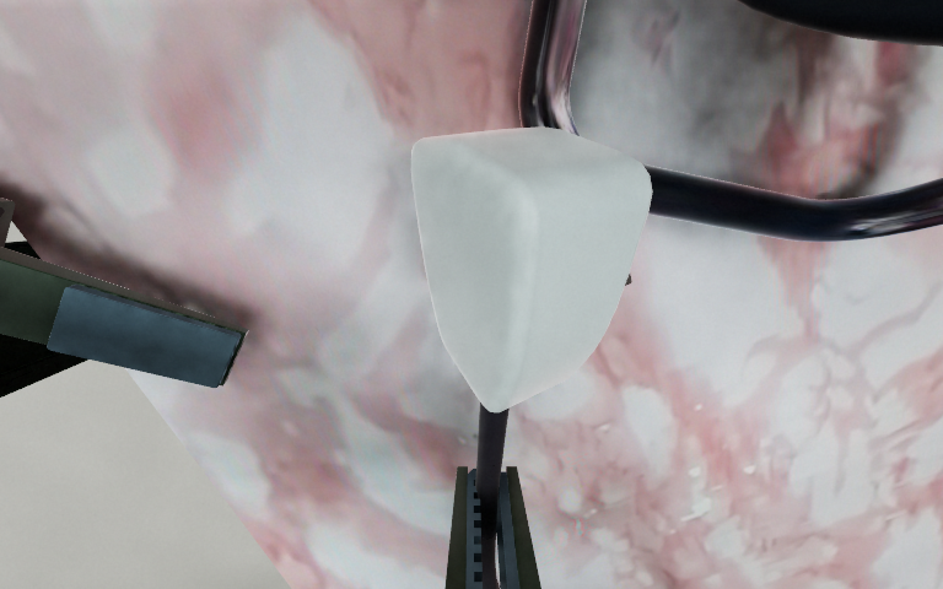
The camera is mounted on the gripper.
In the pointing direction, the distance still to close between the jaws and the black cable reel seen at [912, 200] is 6 centimeters.
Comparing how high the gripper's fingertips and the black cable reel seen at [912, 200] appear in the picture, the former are lower.
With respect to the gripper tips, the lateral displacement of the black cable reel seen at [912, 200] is 17 centimeters to the right.
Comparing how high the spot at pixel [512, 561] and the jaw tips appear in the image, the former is lower.
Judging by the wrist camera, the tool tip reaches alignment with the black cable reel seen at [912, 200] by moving up.
